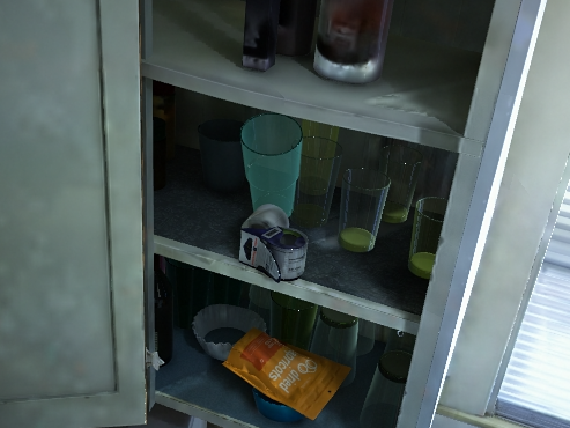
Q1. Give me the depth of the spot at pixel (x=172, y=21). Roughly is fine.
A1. Roughly 106 cm from the viewpoint.

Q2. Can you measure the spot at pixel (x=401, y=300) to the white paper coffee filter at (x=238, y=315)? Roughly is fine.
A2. About 46 cm.

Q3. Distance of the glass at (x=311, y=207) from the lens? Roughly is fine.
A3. Approximately 113 cm.

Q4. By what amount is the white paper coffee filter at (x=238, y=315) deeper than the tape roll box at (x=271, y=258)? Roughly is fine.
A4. 39 cm farther.

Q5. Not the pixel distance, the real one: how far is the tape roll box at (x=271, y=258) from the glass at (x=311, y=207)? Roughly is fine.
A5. About 16 cm apart.

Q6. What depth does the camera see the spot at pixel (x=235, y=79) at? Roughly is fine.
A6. Looks like 89 cm.

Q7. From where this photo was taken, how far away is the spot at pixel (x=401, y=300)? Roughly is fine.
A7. The spot at pixel (x=401, y=300) sits about 100 cm away.

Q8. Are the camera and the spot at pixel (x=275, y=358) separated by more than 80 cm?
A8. Yes

